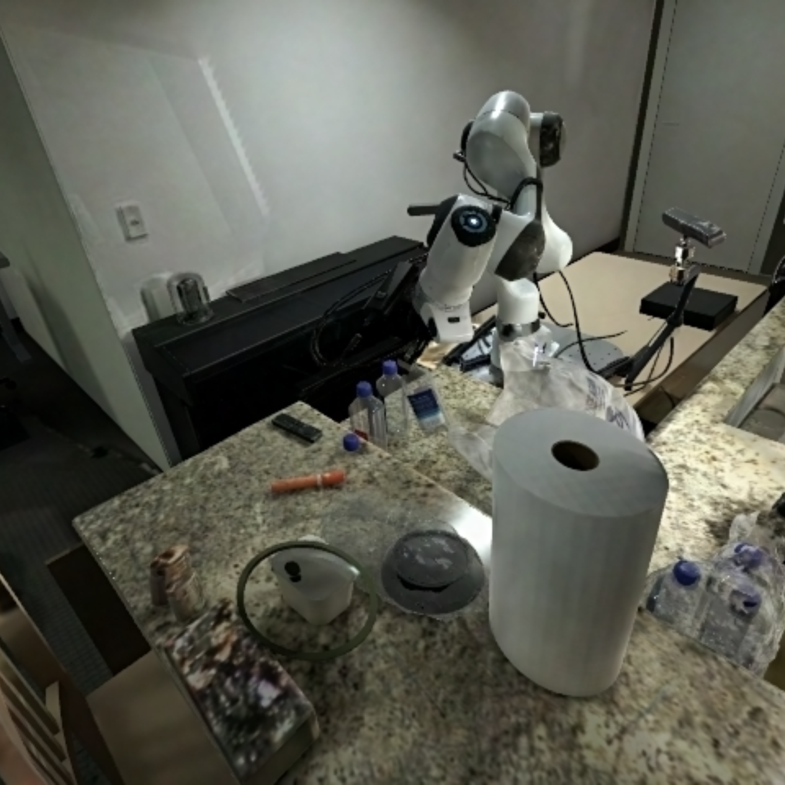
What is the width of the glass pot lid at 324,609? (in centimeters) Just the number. 18
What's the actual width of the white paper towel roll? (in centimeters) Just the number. 15
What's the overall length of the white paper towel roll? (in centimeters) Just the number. 31
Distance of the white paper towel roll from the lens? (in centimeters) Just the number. 48
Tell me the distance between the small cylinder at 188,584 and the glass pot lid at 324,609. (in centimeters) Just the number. 20
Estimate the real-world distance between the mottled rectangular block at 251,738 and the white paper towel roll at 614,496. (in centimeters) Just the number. 44
